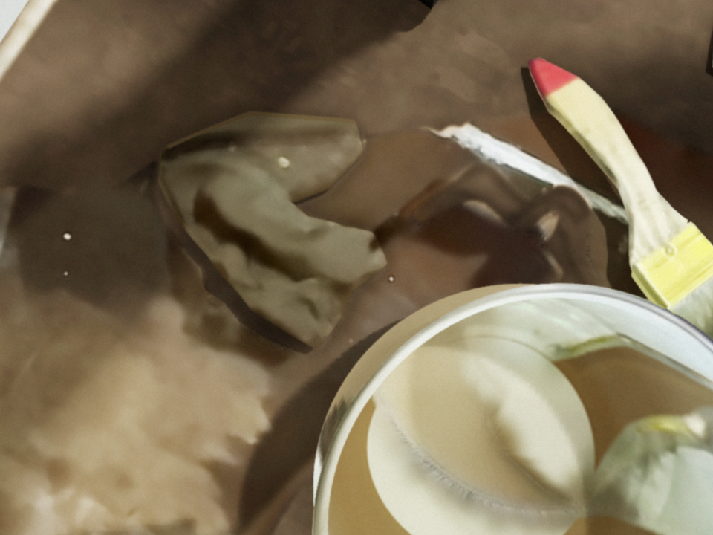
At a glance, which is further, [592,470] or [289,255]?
[592,470]

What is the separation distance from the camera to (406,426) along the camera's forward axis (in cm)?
26.2

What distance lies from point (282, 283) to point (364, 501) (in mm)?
124

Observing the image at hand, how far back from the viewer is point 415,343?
17.5 centimetres

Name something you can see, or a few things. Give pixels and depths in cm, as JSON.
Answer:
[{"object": "crumpled olive-brown rag", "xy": [268, 163], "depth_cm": 24.8}, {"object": "paint brush", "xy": [679, 267], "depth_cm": 25.3}]

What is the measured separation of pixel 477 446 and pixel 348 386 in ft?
0.330

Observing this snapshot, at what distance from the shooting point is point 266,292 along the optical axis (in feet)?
0.797

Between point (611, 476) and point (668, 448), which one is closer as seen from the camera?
point (668, 448)

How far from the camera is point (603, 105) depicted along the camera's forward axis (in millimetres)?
248

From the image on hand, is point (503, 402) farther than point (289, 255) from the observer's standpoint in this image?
Yes

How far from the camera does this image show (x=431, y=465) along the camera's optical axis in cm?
26.2

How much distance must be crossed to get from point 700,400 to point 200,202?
24.9cm

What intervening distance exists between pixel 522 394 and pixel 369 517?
0.104 meters

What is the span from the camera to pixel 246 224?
9.24 inches

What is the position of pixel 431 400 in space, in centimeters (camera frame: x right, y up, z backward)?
(4.0, -7.2, -26.2)

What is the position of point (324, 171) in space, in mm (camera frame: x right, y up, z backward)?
(-18, 52, -254)

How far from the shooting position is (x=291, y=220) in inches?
9.68

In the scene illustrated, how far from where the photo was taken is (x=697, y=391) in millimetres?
213
